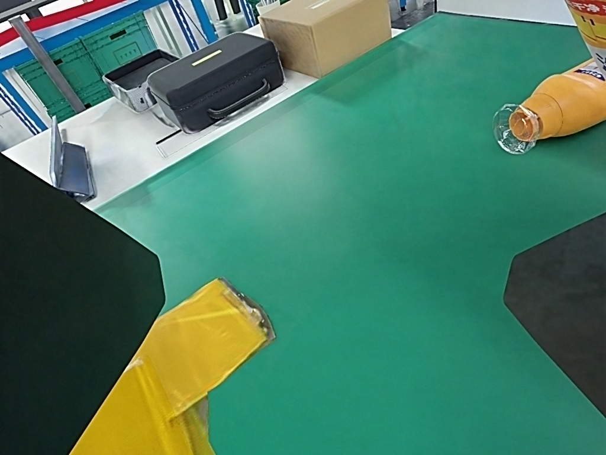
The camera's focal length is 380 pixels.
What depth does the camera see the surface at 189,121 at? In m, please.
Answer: 0.79
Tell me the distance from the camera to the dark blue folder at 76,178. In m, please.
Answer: 0.75
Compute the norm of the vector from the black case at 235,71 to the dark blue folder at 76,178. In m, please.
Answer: 0.38
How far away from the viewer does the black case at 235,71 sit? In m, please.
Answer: 0.79
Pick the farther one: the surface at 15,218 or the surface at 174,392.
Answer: surface at 174,392
